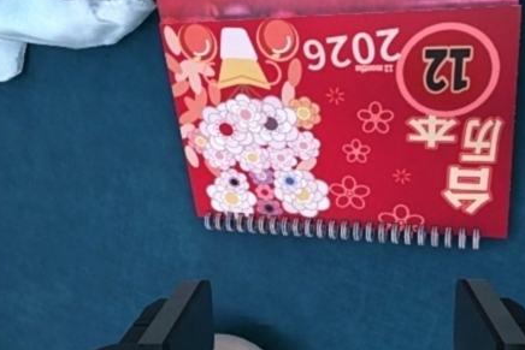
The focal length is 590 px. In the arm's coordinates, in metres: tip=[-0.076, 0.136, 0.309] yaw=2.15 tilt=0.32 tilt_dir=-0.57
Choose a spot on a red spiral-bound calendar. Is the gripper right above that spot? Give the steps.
Red spiral-bound calendar: pixel (271, 41)
Where the gripper would land: (439, 120)
Offset right in the picture ≈ -0.102 m
Offset up in the picture ≈ 0.043 m
Picture right, in the arm's axes = (cos(yaw), sin(yaw)) = (cos(2.15), sin(2.15)) = (-0.547, 0.837)
Picture up, in the arm's axes = (-sin(yaw), cos(yaw)) = (-0.837, -0.547)
Move = offset right · picture right + offset up · picture up = -0.102 · (-0.547, 0.837) + 0.043 · (-0.837, -0.547) = (0.020, -0.109) m
New position = tip + move = (-0.076, 0.136) + (0.020, -0.109) = (-0.056, 0.027) m
Distance to move = √(0.020² + (-0.109)²) = 0.111 m
Lined up (within 0.02 m)? 0.111 ≥ 0.02, so no
